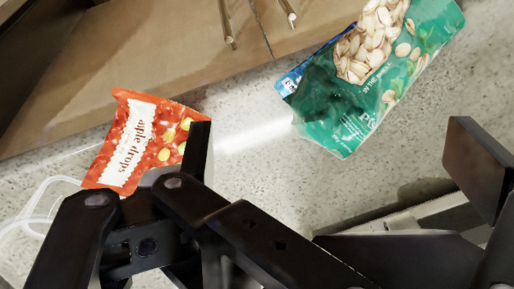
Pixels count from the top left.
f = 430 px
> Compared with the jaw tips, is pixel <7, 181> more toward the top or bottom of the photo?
Bottom.
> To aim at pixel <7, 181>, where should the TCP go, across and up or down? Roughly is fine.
0.29 metres to the left and 0.19 metres down.
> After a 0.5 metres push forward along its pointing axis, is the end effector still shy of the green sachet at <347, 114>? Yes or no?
No.
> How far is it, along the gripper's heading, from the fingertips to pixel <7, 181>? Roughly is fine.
About 0.25 metres.
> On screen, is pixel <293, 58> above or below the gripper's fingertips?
Above.
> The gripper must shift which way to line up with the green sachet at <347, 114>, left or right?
Right.
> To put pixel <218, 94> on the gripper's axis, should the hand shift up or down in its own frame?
Down.
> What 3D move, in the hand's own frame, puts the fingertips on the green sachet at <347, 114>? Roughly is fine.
0.07 metres to the right, 0.10 metres down and 0.22 metres forward.
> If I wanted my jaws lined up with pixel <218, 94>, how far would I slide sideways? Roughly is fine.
0.06 metres to the left.
